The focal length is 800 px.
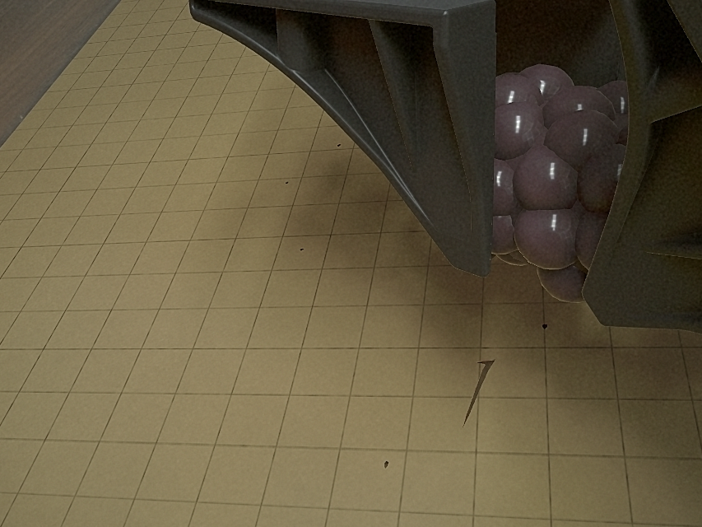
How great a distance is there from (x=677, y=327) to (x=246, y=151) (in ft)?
1.06

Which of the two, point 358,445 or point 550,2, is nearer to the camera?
point 550,2

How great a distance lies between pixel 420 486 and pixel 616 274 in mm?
120

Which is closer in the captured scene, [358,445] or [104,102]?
[358,445]

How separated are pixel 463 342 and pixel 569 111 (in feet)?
0.44

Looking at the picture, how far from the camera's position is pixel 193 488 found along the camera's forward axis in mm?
301

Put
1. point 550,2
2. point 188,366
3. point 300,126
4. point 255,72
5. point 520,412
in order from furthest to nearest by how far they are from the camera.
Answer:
point 255,72 → point 300,126 → point 188,366 → point 520,412 → point 550,2

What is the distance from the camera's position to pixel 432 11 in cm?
18.7

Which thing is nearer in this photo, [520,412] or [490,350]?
[520,412]

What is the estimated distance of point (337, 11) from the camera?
0.21 m

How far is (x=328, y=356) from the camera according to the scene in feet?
1.11

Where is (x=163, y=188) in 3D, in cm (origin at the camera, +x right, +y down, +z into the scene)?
(-10.8, -4.3, 46.0)

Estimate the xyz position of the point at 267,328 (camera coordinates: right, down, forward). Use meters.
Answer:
(-0.038, 0.029, 0.359)

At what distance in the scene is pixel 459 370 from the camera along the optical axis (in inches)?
12.67

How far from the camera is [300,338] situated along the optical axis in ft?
1.15

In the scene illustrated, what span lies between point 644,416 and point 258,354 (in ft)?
0.52

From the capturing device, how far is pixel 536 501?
27.3 centimetres

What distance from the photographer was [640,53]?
0.14 metres

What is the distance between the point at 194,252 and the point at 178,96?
0.17 m

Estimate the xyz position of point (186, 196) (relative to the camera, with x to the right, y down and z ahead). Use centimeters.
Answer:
(-9.3, -3.8, 45.0)

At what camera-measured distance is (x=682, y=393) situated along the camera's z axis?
0.30 m

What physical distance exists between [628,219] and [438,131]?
0.06 metres

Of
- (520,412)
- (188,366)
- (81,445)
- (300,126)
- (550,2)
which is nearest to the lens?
(550,2)
